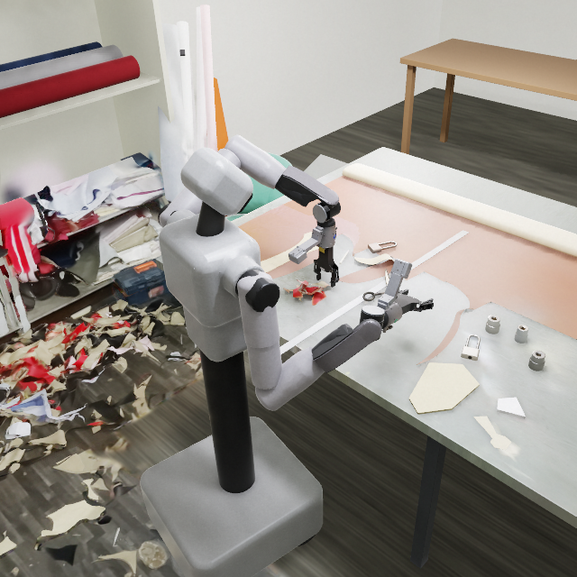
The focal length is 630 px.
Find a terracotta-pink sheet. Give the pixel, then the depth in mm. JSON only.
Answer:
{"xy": [496, 273], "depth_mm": 2151}

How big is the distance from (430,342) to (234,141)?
84.0 centimetres

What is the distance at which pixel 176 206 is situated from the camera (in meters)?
1.82

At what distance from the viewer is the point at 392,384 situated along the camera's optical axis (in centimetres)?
173.1

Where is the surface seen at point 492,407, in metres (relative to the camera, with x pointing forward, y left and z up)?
(1.652, -0.533, -0.309)

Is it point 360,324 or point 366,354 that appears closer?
point 360,324

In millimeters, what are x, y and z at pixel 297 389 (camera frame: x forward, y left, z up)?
(1630, -24, -261)

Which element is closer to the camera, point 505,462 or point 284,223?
point 505,462

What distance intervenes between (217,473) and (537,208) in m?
1.60

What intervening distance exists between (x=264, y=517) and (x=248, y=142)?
1223 millimetres

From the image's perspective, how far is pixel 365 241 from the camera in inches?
92.56

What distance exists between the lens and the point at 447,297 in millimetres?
2052

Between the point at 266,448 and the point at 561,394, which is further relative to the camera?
the point at 266,448

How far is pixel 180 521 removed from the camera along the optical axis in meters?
2.11

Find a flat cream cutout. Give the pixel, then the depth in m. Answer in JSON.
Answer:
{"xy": [503, 440], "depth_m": 1.559}

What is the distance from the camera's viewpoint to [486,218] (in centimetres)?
239.7

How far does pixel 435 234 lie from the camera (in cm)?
237.3

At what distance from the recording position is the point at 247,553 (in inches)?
81.20

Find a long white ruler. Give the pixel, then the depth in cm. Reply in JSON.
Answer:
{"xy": [296, 340], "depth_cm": 189.3}

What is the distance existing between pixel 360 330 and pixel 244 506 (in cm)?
93.4
